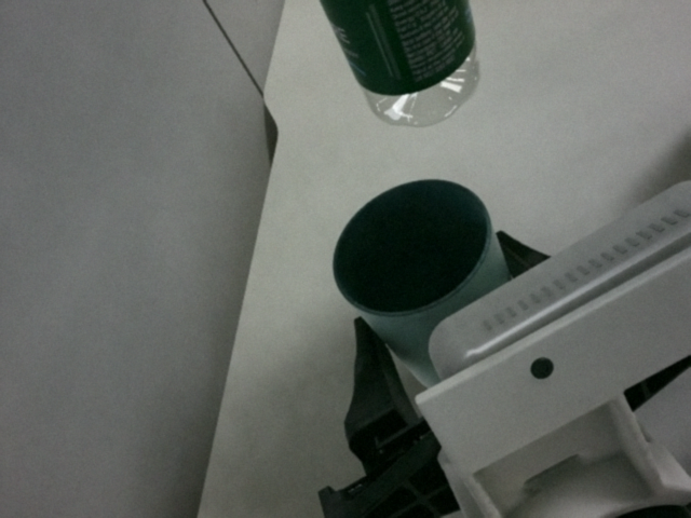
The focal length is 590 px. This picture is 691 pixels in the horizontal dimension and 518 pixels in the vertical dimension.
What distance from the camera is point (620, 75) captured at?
42.0cm

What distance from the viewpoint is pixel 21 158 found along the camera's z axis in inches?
11.45

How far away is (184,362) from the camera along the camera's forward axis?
404 millimetres

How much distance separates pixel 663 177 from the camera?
37.1 cm

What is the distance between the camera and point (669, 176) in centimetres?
37.0

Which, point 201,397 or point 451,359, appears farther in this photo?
point 201,397

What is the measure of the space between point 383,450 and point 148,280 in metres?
0.21

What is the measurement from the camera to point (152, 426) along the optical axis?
370 mm

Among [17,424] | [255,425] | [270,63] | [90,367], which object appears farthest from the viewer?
[270,63]

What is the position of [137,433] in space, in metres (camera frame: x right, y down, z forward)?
(-0.125, 0.105, 0.356)

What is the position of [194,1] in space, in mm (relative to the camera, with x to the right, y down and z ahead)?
(-114, -195, 447)

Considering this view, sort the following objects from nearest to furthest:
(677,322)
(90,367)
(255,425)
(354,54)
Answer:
(677,322) → (354,54) → (90,367) → (255,425)

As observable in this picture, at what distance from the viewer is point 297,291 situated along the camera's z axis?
42.1 centimetres

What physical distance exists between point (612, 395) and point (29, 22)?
12.45 inches

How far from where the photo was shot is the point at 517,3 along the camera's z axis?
19.28 inches

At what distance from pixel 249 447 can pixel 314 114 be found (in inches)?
10.93

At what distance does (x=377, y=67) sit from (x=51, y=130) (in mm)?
178

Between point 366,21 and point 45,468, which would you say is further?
point 45,468

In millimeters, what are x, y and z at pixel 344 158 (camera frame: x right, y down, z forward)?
(0, -80, 469)

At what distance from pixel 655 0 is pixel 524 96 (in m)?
0.12

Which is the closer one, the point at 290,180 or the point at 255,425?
the point at 255,425

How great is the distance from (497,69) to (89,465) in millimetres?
392

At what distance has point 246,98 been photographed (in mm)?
513
